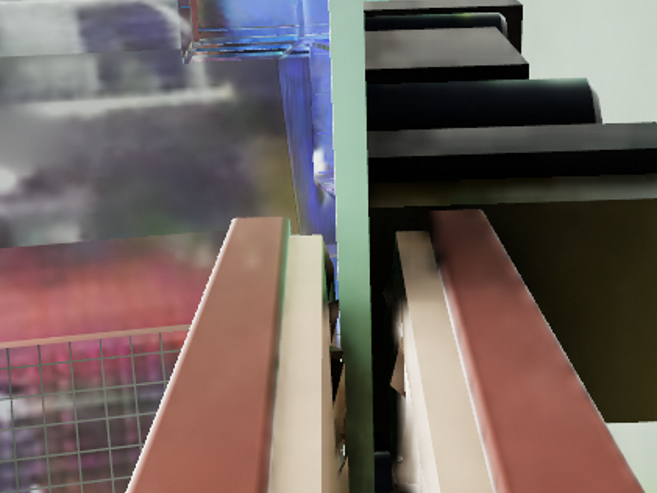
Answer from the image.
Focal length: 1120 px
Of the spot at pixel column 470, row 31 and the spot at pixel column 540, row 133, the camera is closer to the spot at pixel column 540, row 133.
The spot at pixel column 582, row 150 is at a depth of 3.3 inches.
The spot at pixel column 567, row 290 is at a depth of 3.2 inches.
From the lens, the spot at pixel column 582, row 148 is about 3.3 inches away.
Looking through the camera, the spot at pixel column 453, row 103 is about 4.1 inches away.
